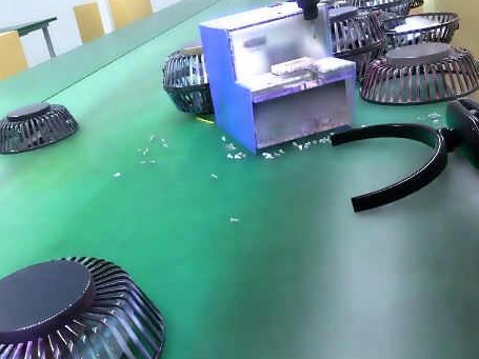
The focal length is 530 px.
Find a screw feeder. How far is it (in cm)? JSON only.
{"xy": [254, 96], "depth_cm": 56.0}
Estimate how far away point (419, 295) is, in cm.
32.1
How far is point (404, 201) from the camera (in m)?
0.43
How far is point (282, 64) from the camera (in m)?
0.59
